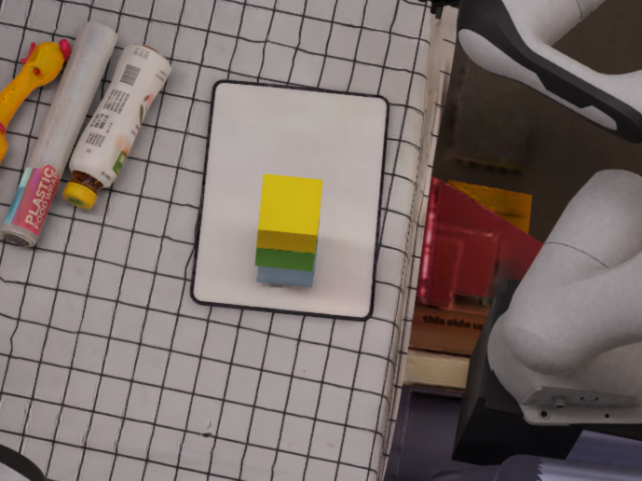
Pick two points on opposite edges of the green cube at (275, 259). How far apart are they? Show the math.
Physical span ≈ 7.5 cm
Endpoints: (255, 259), (314, 259)
Span in the image = 314 - 255 = 59 px
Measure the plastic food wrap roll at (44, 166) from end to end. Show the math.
Physical span ≈ 30.1 cm
Endpoints: (14, 243), (102, 24)
Span in the image = sqrt((102 - 14)^2 + (243 - 24)^2) = 236 px
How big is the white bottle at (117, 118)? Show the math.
Physical span ≈ 19.7 cm
Endpoints: (84, 186), (153, 48)
Span in the image = sqrt((153 - 84)^2 + (186 - 48)^2) = 154 px
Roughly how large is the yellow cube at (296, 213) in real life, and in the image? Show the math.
Physical span ≈ 7.0 cm
Endpoints: (259, 210), (319, 216)
Span in the image = sqrt((319 - 259)^2 + (216 - 210)^2) = 60 px
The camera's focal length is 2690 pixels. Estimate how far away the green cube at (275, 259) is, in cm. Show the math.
Depth = focal length * physical span / span in the image = 2690 * 7.5 / 59 = 341.9 cm
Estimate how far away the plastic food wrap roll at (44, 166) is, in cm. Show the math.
Depth = focal length * physical span / span in the image = 2690 * 30.1 / 236 = 343.1 cm
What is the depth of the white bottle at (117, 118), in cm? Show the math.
Depth = focal length * physical span / span in the image = 2690 * 19.7 / 154 = 344.1 cm
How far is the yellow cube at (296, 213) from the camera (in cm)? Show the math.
Depth = focal length * physical span / span in the image = 2690 * 7.0 / 60 = 313.8 cm
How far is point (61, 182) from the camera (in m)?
3.40
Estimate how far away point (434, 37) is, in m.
3.54
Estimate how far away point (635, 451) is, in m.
3.67
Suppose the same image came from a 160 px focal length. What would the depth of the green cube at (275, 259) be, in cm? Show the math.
Depth = focal length * physical span / span in the image = 160 * 7.5 / 59 = 20.3 cm
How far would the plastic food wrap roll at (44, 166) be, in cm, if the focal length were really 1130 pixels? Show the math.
Depth = focal length * physical span / span in the image = 1130 * 30.1 / 236 = 144.1 cm
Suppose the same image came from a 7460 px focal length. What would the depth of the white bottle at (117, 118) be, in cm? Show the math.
Depth = focal length * physical span / span in the image = 7460 * 19.7 / 154 = 954.3 cm
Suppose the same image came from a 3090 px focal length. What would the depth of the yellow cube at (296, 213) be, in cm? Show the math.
Depth = focal length * physical span / span in the image = 3090 * 7.0 / 60 = 360.5 cm
